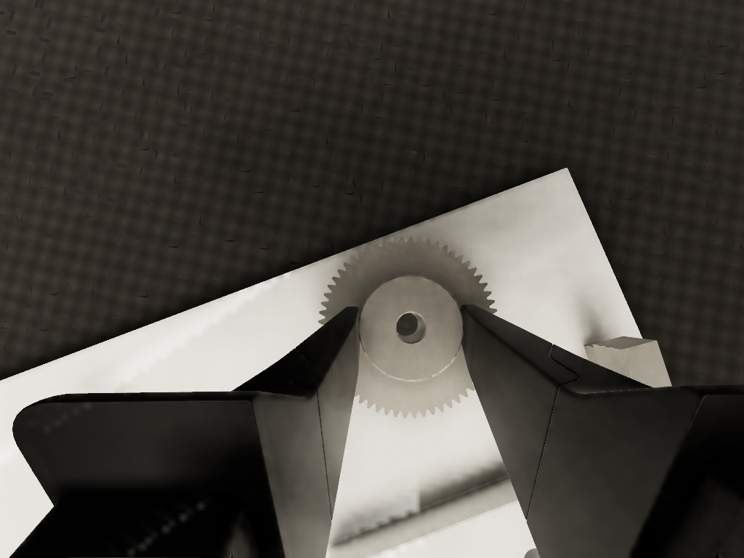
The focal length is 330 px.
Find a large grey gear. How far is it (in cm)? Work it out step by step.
Position in the image: (411, 372)
Opposite edges: (373, 242), (451, 402)
Apparent size = sqrt((451 - 373)^2 + (402 - 242)^2) = 178 px
Real size ≈ 6.1 cm
Depth = focal length * real size / apparent size = 330 * 6.1 / 178 = 11.3 cm
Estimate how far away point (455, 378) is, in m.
0.114
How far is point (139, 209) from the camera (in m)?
0.156
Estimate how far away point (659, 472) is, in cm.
4.1
